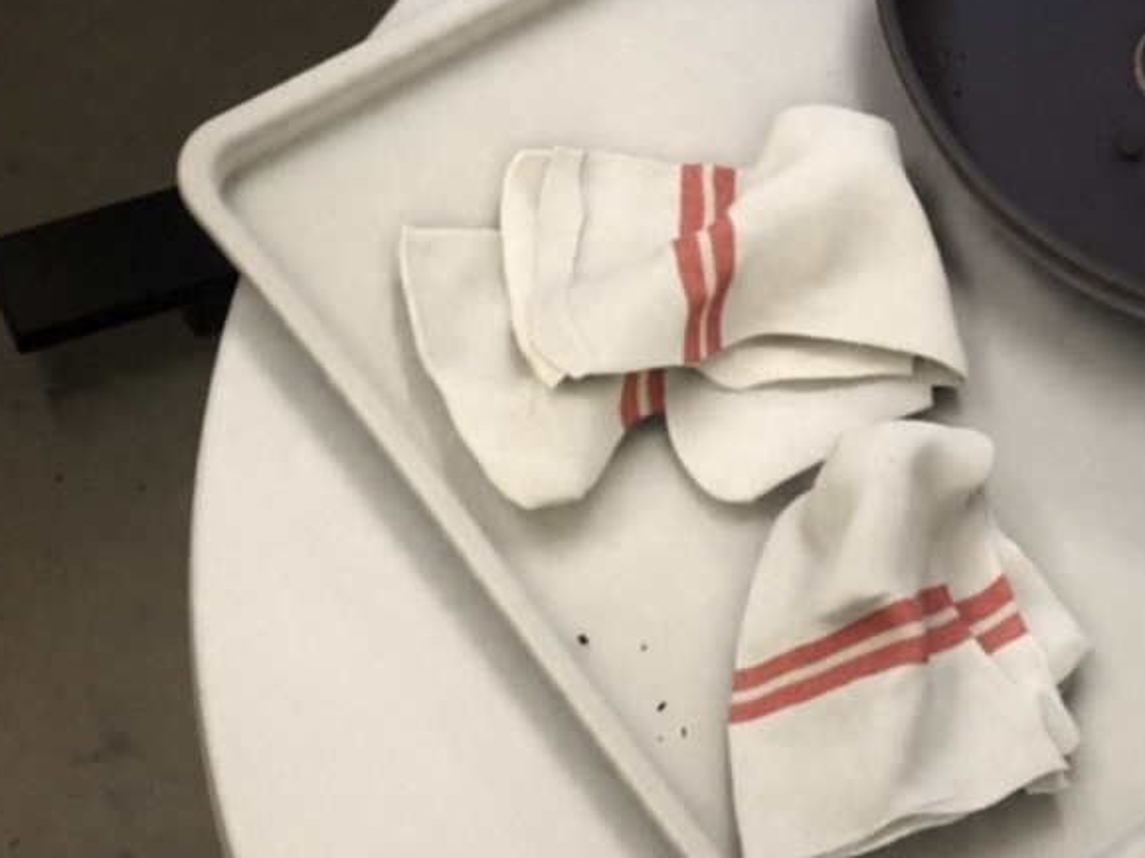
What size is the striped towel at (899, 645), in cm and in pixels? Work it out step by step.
True size ≈ 15.4 cm
Opposite edges: (860, 427), (932, 825)
Apparent size = √((932 − 860)² + (825 − 427)²) = 404 px
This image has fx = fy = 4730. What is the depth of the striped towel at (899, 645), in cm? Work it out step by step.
Distance = focal length × true size / apparent size = 4730 × 15.4 / 404 = 180.3 cm
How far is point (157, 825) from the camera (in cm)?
253.1
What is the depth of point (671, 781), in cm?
177.1
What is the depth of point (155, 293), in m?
2.579
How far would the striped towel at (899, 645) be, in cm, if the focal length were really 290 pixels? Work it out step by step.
Distance = focal length × true size / apparent size = 290 × 15.4 / 404 = 11.1 cm
